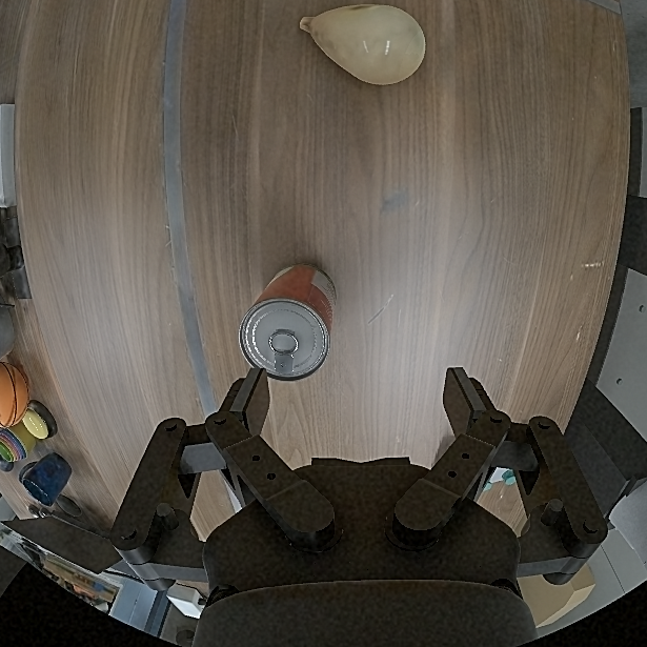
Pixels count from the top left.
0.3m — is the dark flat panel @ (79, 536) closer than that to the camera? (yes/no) No.
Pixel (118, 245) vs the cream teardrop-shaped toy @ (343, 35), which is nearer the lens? The cream teardrop-shaped toy @ (343, 35) is nearer the lens.
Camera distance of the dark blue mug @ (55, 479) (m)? I'd say 0.530m.
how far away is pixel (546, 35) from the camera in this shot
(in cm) Close to 20.7cm.
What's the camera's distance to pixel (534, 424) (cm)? Estimated at 10.7cm.
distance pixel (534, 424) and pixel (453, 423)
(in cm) Around 4.0cm.
